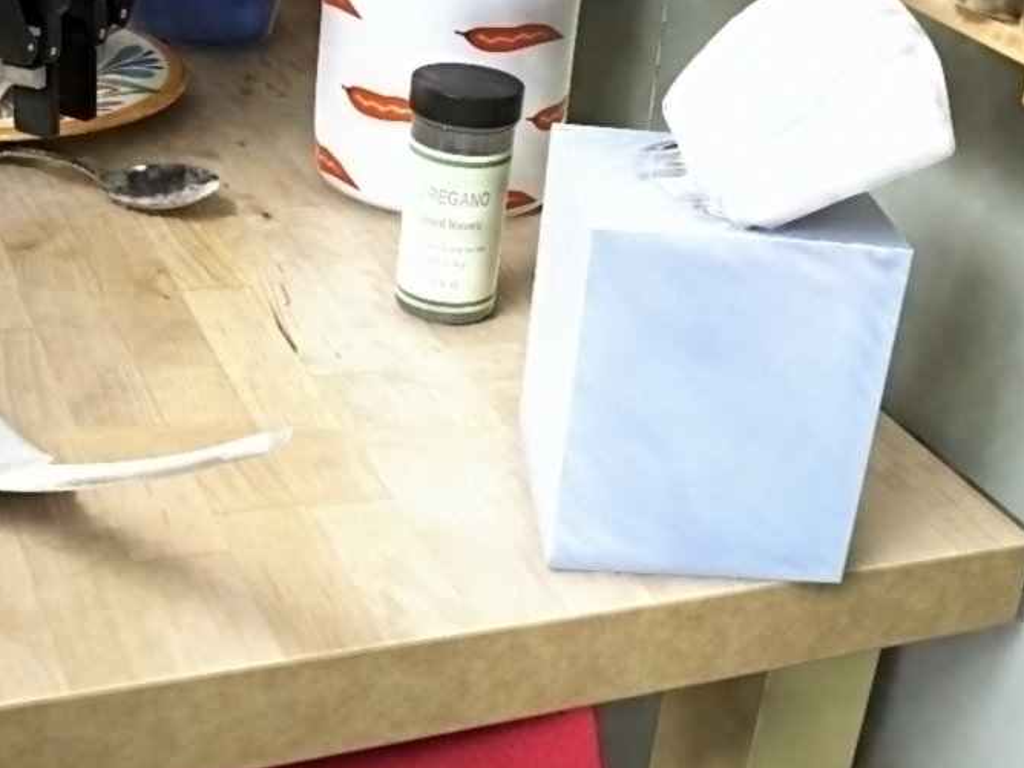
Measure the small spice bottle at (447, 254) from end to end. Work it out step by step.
True span ≈ 9.3 cm
Opposite edges: (440, 323), (462, 127)
Span in the image = √((462 − 440)² + (323 − 127)²) = 197 px
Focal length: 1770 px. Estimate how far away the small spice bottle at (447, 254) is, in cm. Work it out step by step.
Distance = focal length × true span / span in the image = 1770 × 9.3 / 197 = 83.6 cm
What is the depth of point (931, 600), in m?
0.698
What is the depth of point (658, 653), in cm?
64.4
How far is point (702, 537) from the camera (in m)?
0.640
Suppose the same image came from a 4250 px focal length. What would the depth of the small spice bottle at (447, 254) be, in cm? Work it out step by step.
Distance = focal length × true span / span in the image = 4250 × 9.3 / 197 = 200.6 cm
